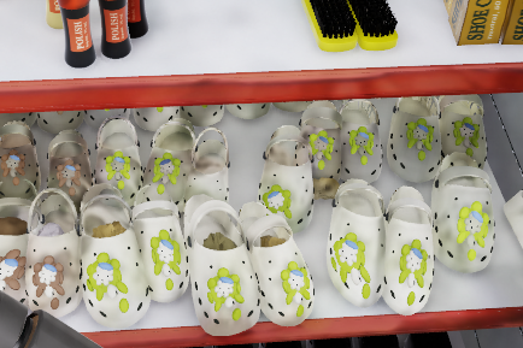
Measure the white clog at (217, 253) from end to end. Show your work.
Real size ≈ 20.6 cm
Edges: (206, 195), (234, 334)
Size in pixels = √((234 − 206)² + (334 − 195)²) = 142 px
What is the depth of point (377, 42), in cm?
100.3
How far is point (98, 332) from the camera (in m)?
1.10
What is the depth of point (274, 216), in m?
1.15
